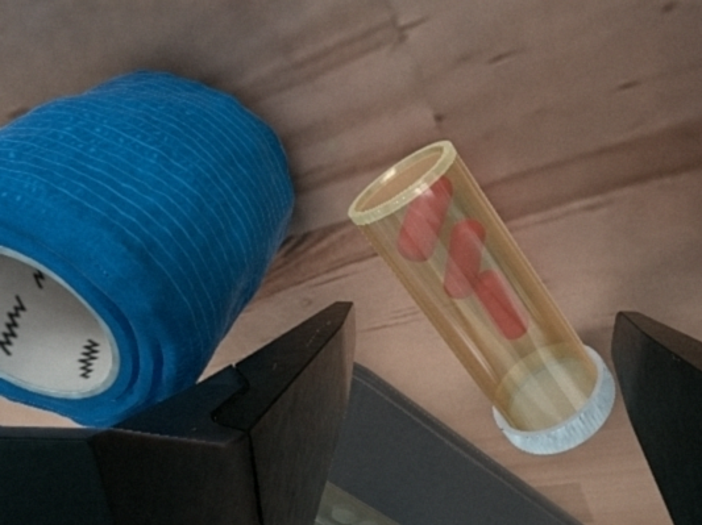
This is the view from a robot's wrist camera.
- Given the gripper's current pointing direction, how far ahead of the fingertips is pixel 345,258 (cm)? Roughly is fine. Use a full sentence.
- The axial distance from the jaws to pixel 345,258 is 2 centimetres.
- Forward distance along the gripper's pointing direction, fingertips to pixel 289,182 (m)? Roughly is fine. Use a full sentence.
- The axial distance from the jaws to pixel 289,182 is 0.01 metres.
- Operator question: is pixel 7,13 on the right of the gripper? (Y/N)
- N
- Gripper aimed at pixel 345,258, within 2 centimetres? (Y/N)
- N
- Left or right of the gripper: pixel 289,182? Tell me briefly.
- Measured against the claw, pixel 289,182 lies left.
